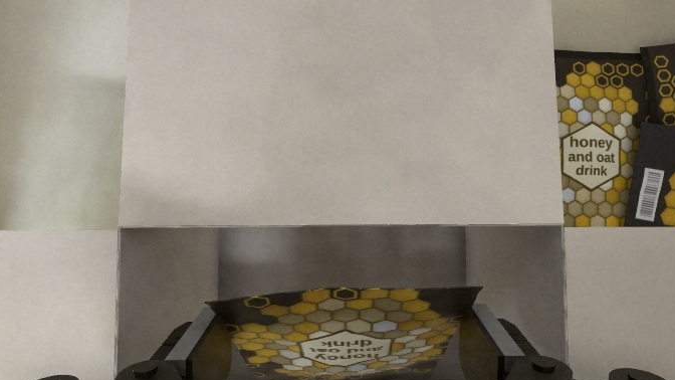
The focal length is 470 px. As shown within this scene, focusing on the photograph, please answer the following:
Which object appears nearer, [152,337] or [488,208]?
[488,208]

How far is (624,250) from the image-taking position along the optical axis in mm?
136

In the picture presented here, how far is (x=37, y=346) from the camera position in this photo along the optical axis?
136 millimetres

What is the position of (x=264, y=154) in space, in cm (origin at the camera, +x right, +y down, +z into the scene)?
(-2.2, -1.1, 14.1)

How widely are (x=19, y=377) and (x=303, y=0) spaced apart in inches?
5.41

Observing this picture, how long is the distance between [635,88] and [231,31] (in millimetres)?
222

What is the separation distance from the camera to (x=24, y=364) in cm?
13.5

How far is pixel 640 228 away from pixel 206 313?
0.131 m

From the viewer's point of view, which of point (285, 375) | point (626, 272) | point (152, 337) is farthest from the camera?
point (285, 375)

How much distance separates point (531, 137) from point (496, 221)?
2.8 cm

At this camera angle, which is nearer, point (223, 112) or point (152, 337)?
point (223, 112)

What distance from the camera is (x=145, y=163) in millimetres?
141

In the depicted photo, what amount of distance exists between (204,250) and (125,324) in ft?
0.269

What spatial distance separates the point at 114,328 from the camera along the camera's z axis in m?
0.138

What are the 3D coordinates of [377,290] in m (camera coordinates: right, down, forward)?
(0.011, 0.027, 0.127)

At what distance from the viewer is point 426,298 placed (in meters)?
0.131

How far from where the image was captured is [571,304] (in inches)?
5.40

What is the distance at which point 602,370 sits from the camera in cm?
13.5

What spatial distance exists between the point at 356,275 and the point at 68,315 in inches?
5.58

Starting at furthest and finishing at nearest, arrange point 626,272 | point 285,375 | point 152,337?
point 285,375 > point 152,337 > point 626,272

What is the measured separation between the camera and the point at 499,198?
0.139 meters

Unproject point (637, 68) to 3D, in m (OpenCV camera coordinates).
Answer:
(0.165, -0.067, 0.252)

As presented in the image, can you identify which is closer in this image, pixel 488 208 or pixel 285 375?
pixel 488 208
